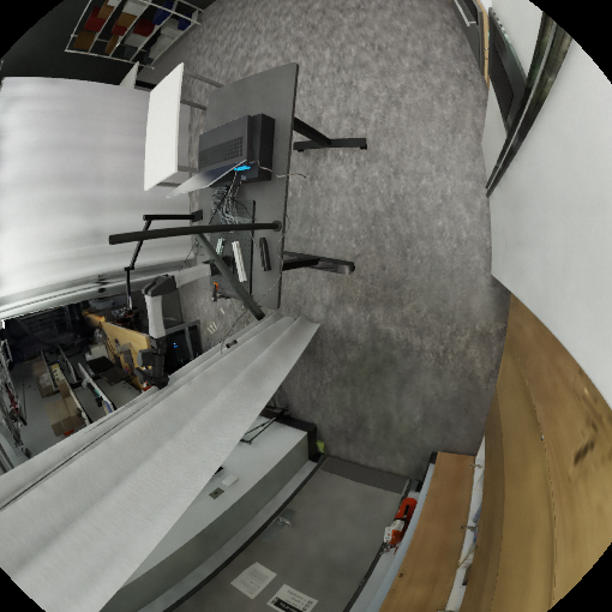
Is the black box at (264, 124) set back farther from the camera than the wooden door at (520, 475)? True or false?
true
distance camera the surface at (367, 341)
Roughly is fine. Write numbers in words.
two hundred six centimetres
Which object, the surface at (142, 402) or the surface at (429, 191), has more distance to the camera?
the surface at (429, 191)
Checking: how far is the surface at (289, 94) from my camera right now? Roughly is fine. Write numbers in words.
ninety-three centimetres
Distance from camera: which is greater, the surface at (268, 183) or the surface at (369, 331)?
the surface at (369, 331)
